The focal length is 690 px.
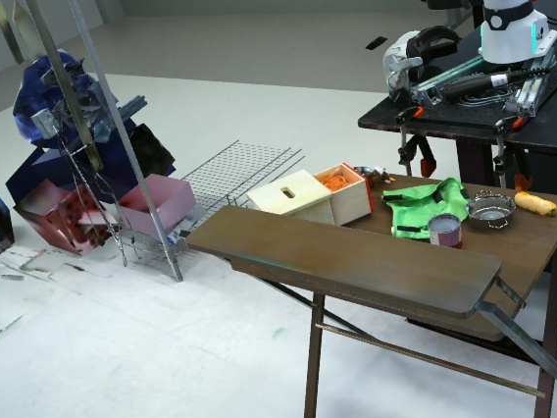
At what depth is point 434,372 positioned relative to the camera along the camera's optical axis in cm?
208.9

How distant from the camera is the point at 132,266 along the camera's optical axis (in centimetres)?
304.2

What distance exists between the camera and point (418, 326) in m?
2.279

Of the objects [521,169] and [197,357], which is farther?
[197,357]

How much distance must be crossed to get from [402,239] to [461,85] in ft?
2.252

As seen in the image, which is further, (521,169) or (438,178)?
(438,178)

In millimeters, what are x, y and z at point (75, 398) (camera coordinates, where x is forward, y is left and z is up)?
(2378, 701, -653)

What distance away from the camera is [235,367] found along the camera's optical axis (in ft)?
7.608

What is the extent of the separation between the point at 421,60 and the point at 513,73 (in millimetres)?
230

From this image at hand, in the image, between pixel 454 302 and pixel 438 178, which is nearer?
pixel 454 302

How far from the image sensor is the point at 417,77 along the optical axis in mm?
1834

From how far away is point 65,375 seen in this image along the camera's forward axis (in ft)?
8.206

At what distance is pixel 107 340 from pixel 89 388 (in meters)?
0.244

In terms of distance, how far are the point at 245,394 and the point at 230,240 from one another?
3.164ft

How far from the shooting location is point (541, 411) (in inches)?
58.34

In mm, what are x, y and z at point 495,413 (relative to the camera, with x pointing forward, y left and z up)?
(1907, -596, -561)

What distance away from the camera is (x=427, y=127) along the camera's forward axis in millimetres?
1749

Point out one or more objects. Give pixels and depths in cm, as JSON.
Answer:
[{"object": "brown white plush toy", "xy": [377, 177], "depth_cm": 166.5}, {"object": "black cylinder", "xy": [474, 86], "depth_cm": 176.2}, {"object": "silver pot", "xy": [490, 209], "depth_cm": 149.1}, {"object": "headset", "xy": [402, 55], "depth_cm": 181.6}, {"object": "yellow bread roll toy", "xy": [527, 200], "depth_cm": 145.2}]
